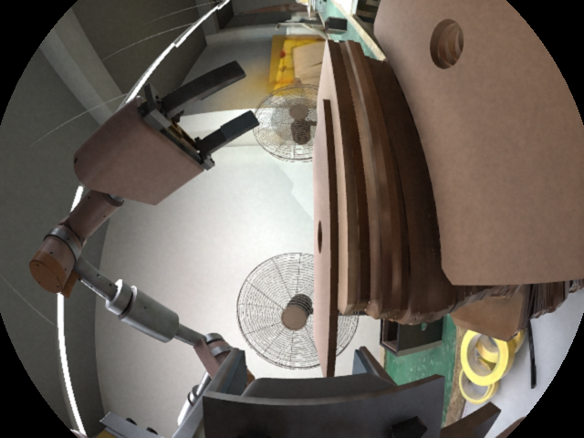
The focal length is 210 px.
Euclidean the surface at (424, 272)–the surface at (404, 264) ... 12mm.
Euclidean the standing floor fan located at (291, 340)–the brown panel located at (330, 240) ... 1103mm.
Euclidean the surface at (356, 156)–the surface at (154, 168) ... 183mm.
